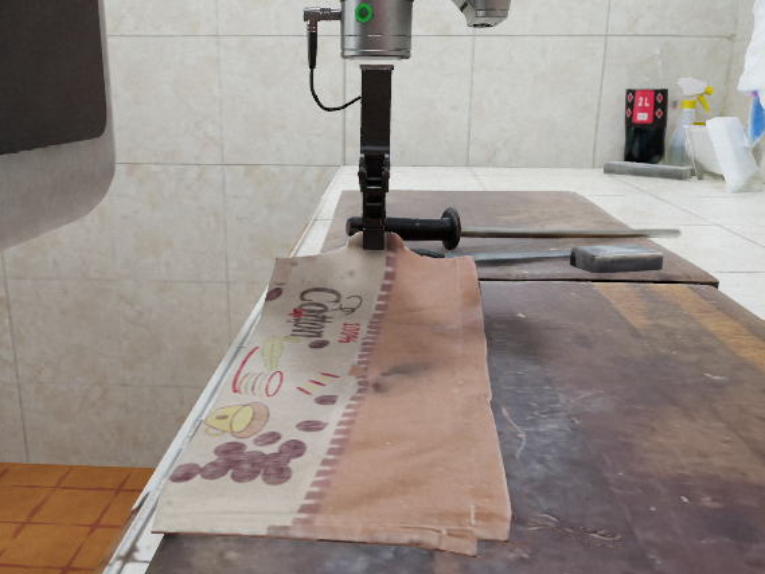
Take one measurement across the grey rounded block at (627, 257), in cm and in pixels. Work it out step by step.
Physical size ~ 9.0 cm
Edge pixels: (570, 260), (663, 256)
Apparent size = sqrt((663 - 570)**2 + (260 - 256)**2) = 93 px
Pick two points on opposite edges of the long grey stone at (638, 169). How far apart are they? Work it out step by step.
Physical size ~ 19.9 cm
Edge pixels: (603, 166), (692, 174)
Apparent size = sqrt((692 - 603)**2 + (174 - 166)**2) = 89 px
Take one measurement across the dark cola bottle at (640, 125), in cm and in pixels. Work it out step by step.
Physical size ~ 9.6 cm
Edge pixels: (624, 125), (666, 127)
Apparent size = sqrt((666 - 624)**2 + (127 - 125)**2) = 42 px
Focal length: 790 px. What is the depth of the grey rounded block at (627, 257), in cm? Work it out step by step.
Depth = focal length * physical size / apparent size = 790 * 9.0 / 93 = 76.5 cm
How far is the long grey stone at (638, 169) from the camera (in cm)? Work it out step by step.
Depth = focal length * physical size / apparent size = 790 * 19.9 / 89 = 176.6 cm
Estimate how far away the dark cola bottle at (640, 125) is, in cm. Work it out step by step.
Depth = focal length * physical size / apparent size = 790 * 9.6 / 42 = 180.6 cm
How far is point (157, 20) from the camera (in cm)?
198.1
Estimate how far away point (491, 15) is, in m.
0.580
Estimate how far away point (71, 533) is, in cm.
202.5
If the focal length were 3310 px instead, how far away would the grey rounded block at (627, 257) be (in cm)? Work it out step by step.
Depth = focal length * physical size / apparent size = 3310 * 9.0 / 93 = 320.3 cm
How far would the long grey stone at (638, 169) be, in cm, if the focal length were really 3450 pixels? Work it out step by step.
Depth = focal length * physical size / apparent size = 3450 * 19.9 / 89 = 771.4 cm
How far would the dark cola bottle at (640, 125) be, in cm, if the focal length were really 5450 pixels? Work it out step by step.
Depth = focal length * physical size / apparent size = 5450 * 9.6 / 42 = 1245.7 cm
